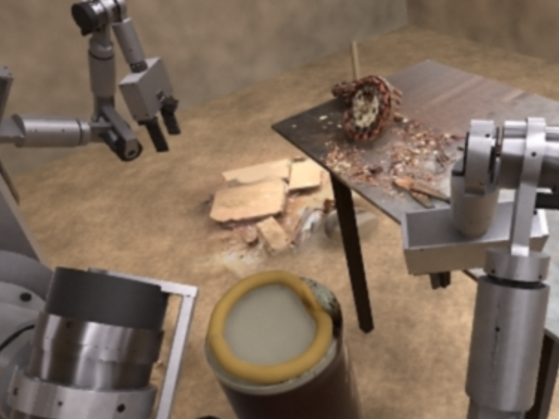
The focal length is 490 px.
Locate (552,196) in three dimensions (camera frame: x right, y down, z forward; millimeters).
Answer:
(204, -10, 350)

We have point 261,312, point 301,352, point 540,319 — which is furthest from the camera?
point 261,312

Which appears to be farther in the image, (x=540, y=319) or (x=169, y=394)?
(x=540, y=319)

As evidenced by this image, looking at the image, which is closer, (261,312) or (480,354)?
(480,354)

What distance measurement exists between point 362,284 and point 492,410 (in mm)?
1325

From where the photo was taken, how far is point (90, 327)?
292 mm

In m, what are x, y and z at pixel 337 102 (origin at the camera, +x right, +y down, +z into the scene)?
(0.173, -0.307, 1.433)

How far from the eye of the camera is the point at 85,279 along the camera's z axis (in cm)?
30.0

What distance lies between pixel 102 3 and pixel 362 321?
1.303 m

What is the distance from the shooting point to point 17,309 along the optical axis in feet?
1.342

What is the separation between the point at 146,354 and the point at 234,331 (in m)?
0.955

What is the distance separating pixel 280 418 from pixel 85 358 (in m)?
0.962

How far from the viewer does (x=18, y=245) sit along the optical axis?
520 millimetres

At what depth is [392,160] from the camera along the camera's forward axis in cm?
111.1

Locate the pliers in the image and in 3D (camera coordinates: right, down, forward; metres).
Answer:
(418,188), at (0.283, -0.041, 0.975)

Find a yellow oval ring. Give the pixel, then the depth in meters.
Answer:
(252,370), 1.074 meters

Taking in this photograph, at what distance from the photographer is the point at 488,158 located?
0.348 m

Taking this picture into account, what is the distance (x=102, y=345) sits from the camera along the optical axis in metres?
0.291

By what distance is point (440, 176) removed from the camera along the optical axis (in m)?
1.016
